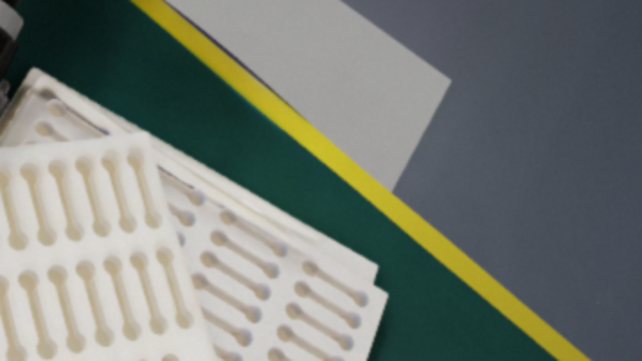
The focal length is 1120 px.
**Question:** Quick one: depth of the spot at (x=56, y=313) in millimetres? Tell me briefly.
**Answer:** 560 millimeters from the camera.

**Question:** I'd like to know which is nearer the camera: the spot at (x=216, y=24) or the spot at (x=148, y=112). Tell me briefly.
**Answer:** The spot at (x=148, y=112) is in front.

**Question:** how far is it the spot at (x=56, y=313) to the spot at (x=148, y=112)
Answer in millimetres. Tell me briefly.
**Answer:** 161 millimeters

**Question:** From this vantage point, how far off is the spot at (x=193, y=132) in millimetres? Tell me briefly.
**Answer:** The depth is 686 millimeters.

**Question:** For this image, determine the depth of the spot at (x=110, y=58). Answer in millimetres. Tell me briefly.
**Answer:** Maybe 678 millimeters.

**Question:** Where along the depth axis is the spot at (x=69, y=132), counting from the camera in millimetres? Tell me briefly.
**Answer:** Approximately 616 millimeters.

